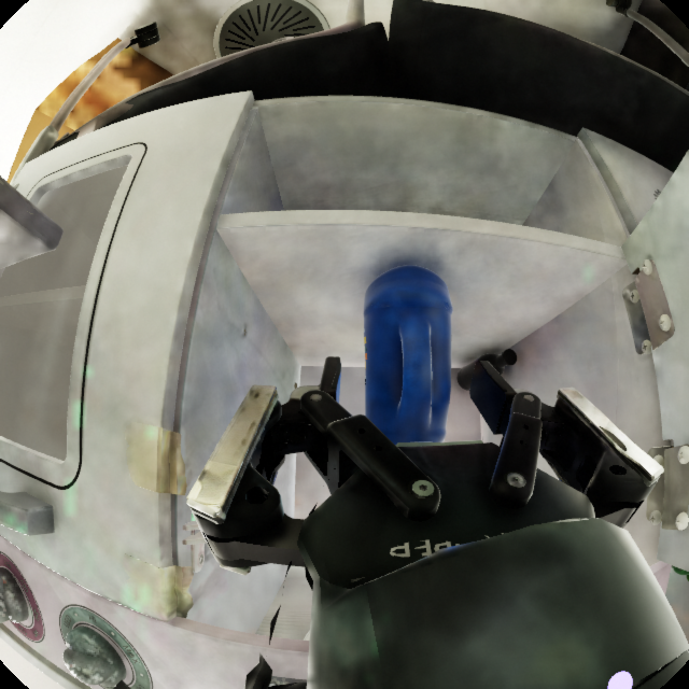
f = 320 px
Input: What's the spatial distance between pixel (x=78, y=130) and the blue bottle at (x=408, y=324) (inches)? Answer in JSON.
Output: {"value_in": 16.6}
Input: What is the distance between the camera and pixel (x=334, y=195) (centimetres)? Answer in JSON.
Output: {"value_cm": 26.0}
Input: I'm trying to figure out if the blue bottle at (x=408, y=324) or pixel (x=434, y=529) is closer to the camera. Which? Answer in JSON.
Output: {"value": "pixel (x=434, y=529)"}
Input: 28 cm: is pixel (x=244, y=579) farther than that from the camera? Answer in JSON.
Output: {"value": false}
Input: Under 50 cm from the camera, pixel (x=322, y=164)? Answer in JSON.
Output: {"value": true}
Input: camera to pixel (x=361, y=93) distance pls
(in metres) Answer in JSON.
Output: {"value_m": 0.221}
